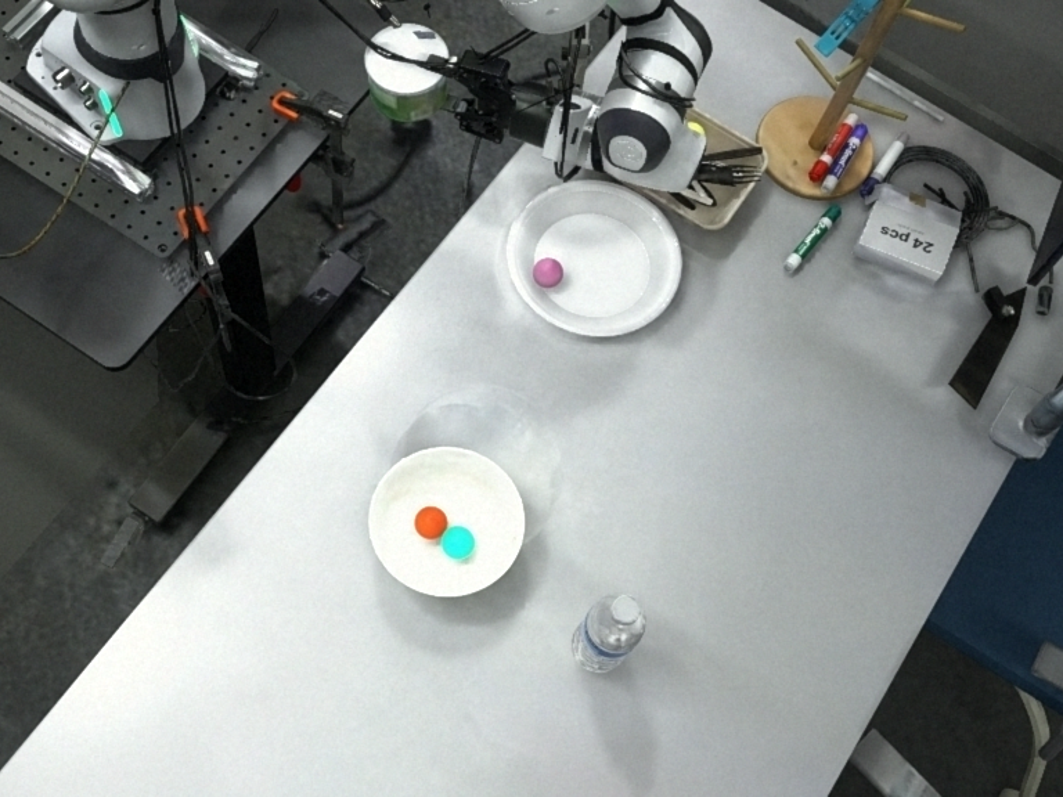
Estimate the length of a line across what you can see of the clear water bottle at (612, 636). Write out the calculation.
True span ≈ 6.0 cm
Edge pixels: (587, 613), (629, 651)
Span in the image = √((629 - 587)² + (651 - 613)²) = 57 px
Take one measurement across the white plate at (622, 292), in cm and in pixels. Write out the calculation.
True span ≈ 23.0 cm
Edge pixels: (506, 258), (682, 258)
Span in the image = 682 - 506 = 176 px
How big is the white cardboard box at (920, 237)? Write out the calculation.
True span ≈ 12.0 cm
Edge pixels: (866, 217), (952, 249)
Span in the image = √((952 - 866)² + (249 - 217)²) = 92 px
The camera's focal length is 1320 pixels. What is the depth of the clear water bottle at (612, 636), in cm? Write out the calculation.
Depth = focal length × true span / span in the image = 1320 × 6.0 / 57 = 138.9 cm
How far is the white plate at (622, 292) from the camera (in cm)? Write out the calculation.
Depth = focal length × true span / span in the image = 1320 × 23.0 / 176 = 172.5 cm
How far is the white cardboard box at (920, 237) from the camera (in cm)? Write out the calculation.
Depth = focal length × true span / span in the image = 1320 × 12.0 / 92 = 172.2 cm
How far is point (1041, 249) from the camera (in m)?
1.59
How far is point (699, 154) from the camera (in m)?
1.57
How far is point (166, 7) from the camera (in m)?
1.48
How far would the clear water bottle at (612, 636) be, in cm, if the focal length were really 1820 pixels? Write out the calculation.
Depth = focal length × true span / span in the image = 1820 × 6.0 / 57 = 191.6 cm
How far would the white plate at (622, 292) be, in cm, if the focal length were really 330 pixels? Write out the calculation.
Depth = focal length × true span / span in the image = 330 × 23.0 / 176 = 43.1 cm
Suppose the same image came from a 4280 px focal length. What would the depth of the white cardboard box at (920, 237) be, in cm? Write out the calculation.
Depth = focal length × true span / span in the image = 4280 × 12.0 / 92 = 558.3 cm
